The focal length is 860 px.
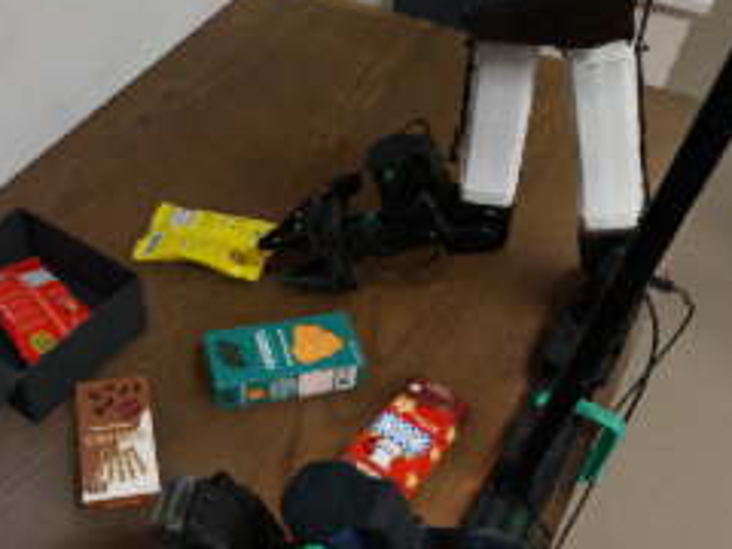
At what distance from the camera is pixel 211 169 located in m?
1.193

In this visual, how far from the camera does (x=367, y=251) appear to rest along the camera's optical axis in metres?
0.967

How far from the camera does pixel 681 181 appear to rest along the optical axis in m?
0.584

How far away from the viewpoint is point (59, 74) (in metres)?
1.268

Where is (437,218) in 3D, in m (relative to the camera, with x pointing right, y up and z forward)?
(0.069, 0.054, 0.911)

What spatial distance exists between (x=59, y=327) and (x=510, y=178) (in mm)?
503

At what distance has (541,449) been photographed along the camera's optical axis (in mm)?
794

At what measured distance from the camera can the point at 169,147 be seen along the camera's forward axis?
1219 mm

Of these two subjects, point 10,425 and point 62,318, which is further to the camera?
point 62,318

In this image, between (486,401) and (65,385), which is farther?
(486,401)

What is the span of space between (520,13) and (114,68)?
2.760 ft

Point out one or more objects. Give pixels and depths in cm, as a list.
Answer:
- yellow snack bag [239,257]: 104.2 cm
- red cookie box [416,437]: 85.3 cm
- teal cookie box [248,373]: 88.6 cm
- brown wafer roll box [111,477]: 79.4 cm

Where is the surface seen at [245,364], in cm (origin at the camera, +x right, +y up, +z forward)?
(-12.9, -9.7, 89.5)

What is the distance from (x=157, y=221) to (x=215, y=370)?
289 millimetres

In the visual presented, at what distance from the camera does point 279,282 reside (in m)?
1.031

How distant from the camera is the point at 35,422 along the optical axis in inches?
33.43

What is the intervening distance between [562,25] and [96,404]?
557 millimetres
